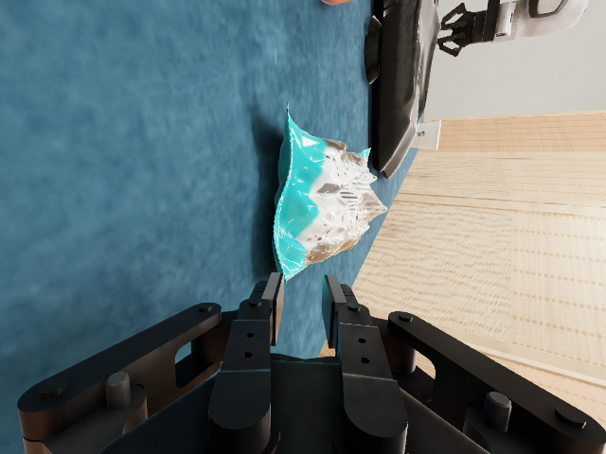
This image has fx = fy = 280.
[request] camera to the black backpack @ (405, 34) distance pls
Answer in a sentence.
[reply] The image puts the black backpack @ (405, 34) at a depth of 40.9 cm.
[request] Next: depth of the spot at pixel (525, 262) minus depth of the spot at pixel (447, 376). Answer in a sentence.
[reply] The difference in camera distance, the spot at pixel (525, 262) minus the spot at pixel (447, 376), is 67.4 cm.
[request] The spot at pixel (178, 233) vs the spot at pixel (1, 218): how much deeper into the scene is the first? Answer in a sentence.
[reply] Depth-wise, the spot at pixel (178, 233) exceeds the spot at pixel (1, 218) by 6.5 cm.
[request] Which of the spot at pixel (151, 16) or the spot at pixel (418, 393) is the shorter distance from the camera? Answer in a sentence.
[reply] Comparing the spot at pixel (151, 16) and the spot at pixel (418, 393), the smaller distance from the camera belongs to the spot at pixel (418, 393).
